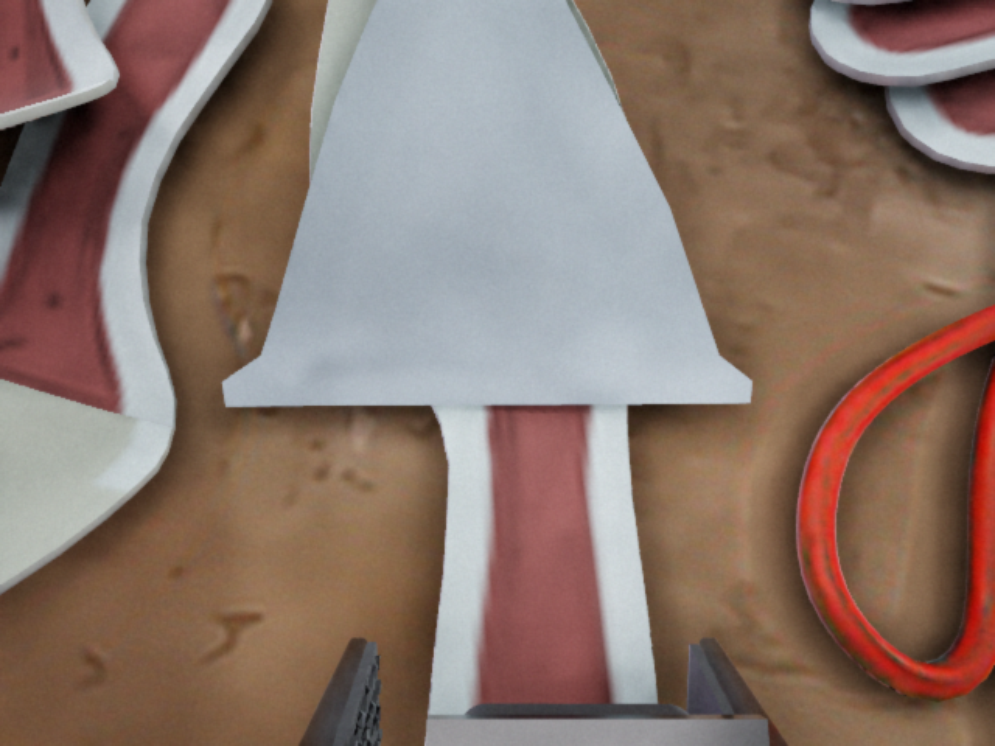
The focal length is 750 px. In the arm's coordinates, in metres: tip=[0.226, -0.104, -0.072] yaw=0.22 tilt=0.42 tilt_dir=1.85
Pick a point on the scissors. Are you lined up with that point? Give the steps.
Scissors: at (974, 641)
Spot straight below the gripper: (532, 685)
Offset right in the image ≈ 0.106 m
Offset up in the image ≈ 0.009 m
Image right, in the arm's axes = (cos(yaw), sin(yaw)) = (cos(0.22), sin(0.22)) = (0.976, 0.218)
Image up, in the arm's axes = (-sin(yaw), cos(yaw)) = (-0.218, 0.976)
Move = offset right · image right + offset up · image up = 0.106 · (0.976, 0.218) + 0.009 · (-0.218, 0.976) = (0.101, 0.032) m
Target = tip + move = (0.226, -0.104) + (0.101, 0.032) = (0.327, -0.072) m
Length of the move = √(0.101² + 0.032²) = 0.106 m
Lined up (within 0.02 m)? 0.106 ≥ 0.02, so no
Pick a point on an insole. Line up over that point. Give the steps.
Insole: at (537, 522)
Spot straight below the gripper: (532, 685)
Offset right in the image ≈ 0.001 m
Offset up in the image ≈ 0.038 m
Image right, in the arm's axes = (cos(yaw), sin(yaw)) = (cos(0.22), sin(0.22)) = (0.976, 0.218)
Image up, in the arm's axes = (-sin(yaw), cos(yaw)) = (-0.218, 0.976)
Move = offset right · image right + offset up · image up = 0.001 · (0.976, 0.218) + 0.038 · (-0.218, 0.976) = (-0.007, 0.037) m
Target = tip + move = (0.226, -0.104) + (-0.007, 0.037) = (0.219, -0.067) m
Length of the move = √((-0.007)² + 0.037²) = 0.038 m
Lined up before moving (within 0.02 m)? 0.038 ≥ 0.02, so no
